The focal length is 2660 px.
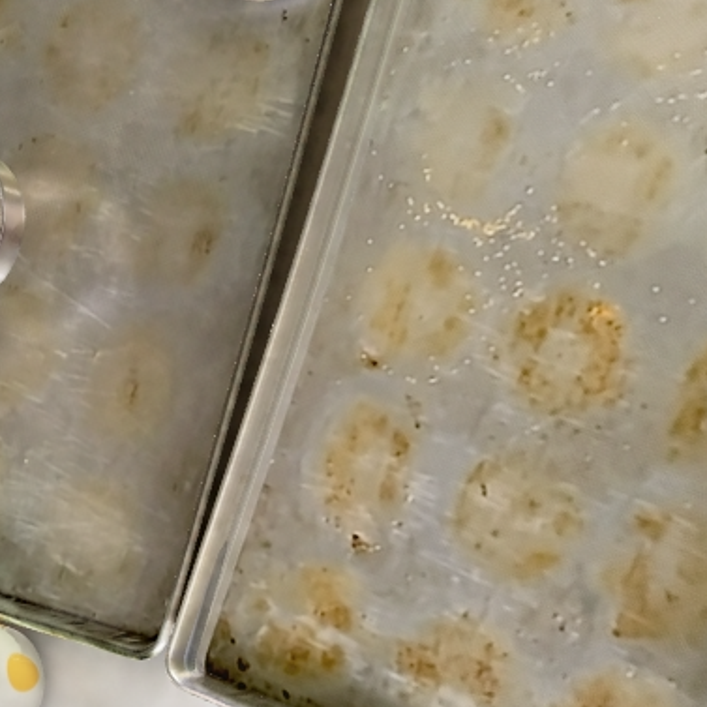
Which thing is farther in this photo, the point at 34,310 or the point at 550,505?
the point at 34,310

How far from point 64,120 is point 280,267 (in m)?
0.242

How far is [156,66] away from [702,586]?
24.56 inches

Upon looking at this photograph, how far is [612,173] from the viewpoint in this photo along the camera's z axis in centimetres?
188.9

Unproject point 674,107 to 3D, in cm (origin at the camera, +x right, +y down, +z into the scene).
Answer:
(22.4, -17.1, 187.2)

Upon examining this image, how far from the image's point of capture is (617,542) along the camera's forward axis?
1.853 meters

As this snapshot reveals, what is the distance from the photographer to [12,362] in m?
2.140

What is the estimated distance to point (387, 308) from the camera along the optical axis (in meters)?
1.960

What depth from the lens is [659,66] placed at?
1881mm

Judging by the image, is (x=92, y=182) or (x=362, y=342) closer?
(x=362, y=342)

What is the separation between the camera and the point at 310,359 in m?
1.984

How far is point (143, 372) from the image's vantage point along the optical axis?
2.078 metres

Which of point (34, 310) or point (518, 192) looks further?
point (34, 310)

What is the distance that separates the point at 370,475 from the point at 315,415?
6.5 cm

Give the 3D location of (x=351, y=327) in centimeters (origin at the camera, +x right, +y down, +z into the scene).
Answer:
(-0.1, -1.9, 197.1)

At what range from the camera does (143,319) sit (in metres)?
2.085

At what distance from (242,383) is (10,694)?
0.988ft
